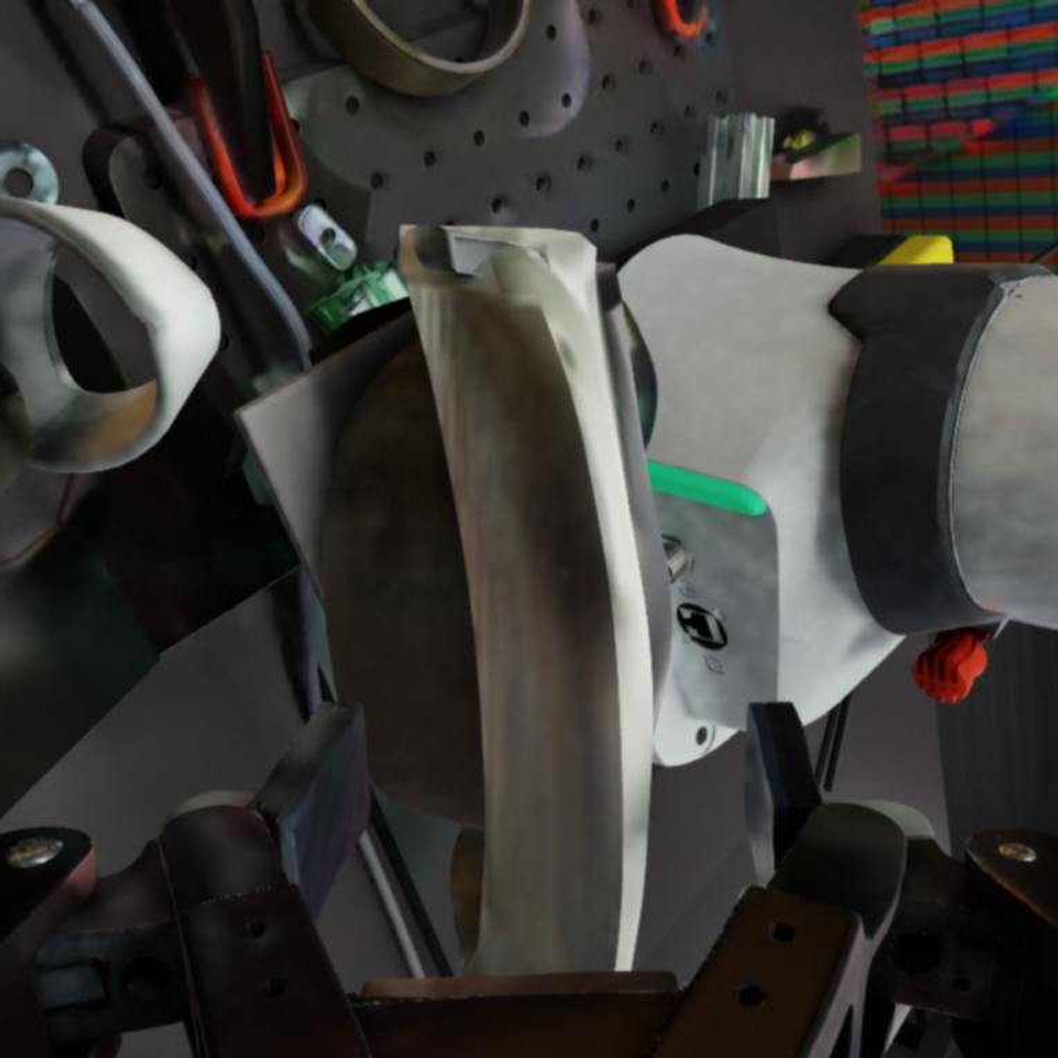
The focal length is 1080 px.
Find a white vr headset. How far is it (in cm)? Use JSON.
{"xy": [521, 458], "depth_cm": 15.6}
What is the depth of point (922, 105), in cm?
109.9
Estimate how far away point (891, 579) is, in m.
0.345
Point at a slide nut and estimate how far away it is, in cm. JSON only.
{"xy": [307, 219], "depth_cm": 35.0}
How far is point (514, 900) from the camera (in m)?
0.186
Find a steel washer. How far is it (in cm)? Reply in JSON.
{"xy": [7, 154], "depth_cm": 29.5}
